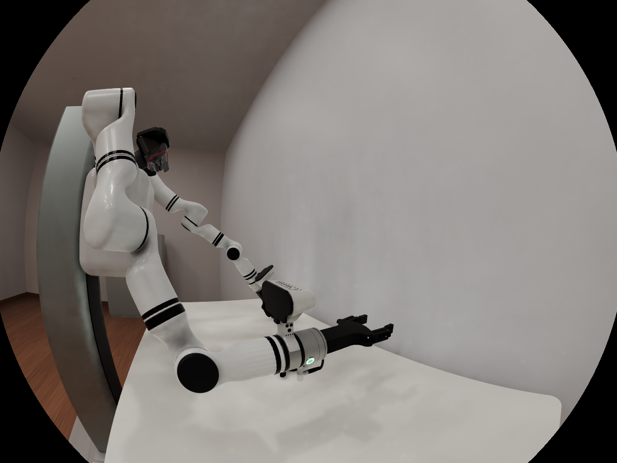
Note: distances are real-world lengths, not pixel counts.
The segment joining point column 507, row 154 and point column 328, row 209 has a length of 677 mm.
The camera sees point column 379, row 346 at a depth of 610 mm.
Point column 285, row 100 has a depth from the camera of 1352 mm.
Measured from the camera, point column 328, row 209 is 888 mm away.
